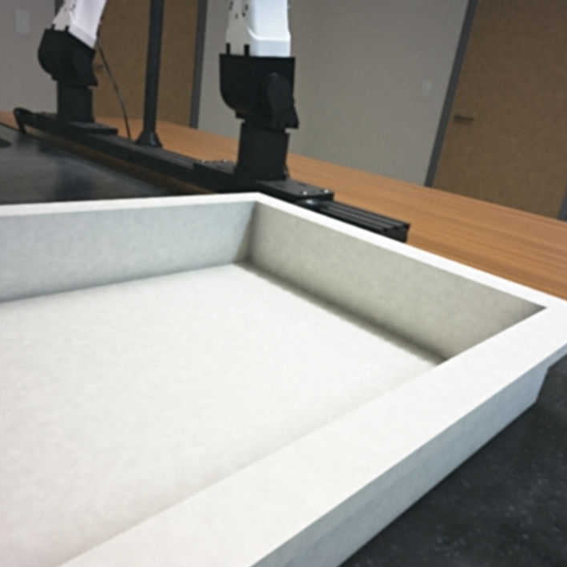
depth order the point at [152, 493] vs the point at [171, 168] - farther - The point at [171, 168].
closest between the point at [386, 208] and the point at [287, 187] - The point at [287, 187].
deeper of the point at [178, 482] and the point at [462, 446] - The point at [462, 446].
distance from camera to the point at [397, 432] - 15 cm.
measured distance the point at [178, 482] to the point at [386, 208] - 70 cm.
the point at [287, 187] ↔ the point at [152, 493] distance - 47 cm.
